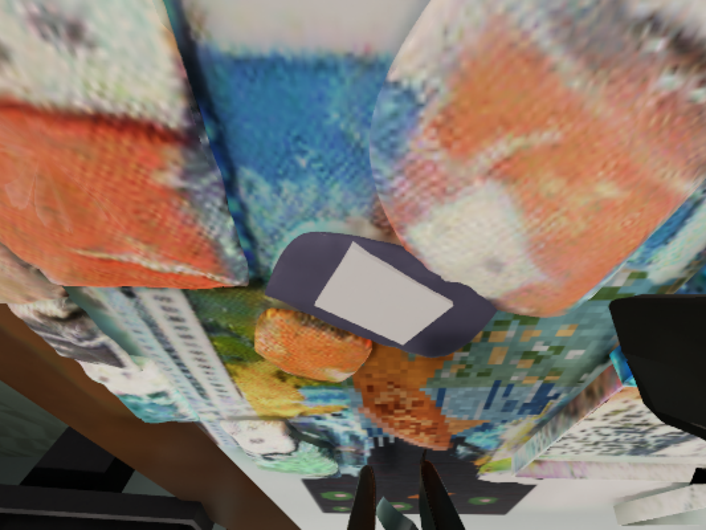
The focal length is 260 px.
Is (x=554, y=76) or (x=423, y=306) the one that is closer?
(x=554, y=76)

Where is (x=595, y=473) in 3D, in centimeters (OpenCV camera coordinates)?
(11.7, 10.0, 11.6)

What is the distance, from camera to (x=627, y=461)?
0.384 feet

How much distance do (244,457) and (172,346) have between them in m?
0.10

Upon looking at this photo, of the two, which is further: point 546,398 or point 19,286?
point 546,398

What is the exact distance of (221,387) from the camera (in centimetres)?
10.3

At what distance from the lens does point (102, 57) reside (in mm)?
39

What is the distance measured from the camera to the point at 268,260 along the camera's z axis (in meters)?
0.07

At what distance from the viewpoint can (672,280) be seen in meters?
0.06

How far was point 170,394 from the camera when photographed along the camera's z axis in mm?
105

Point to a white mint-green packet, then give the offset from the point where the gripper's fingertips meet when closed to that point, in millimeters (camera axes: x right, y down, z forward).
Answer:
(270, 456), offset (-53, 14, 33)

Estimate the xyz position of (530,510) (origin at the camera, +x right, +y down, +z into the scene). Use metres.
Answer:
(0.137, 0.187, 0.189)

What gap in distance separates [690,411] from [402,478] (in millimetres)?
192

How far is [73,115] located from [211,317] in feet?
0.17

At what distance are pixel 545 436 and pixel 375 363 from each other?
0.262 ft

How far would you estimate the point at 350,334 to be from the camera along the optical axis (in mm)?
73

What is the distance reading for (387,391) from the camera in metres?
0.10

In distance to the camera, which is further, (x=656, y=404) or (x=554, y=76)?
(x=554, y=76)

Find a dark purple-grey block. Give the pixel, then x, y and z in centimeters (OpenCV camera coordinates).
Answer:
(366, 306), at (0.4, 1.0, 6.2)
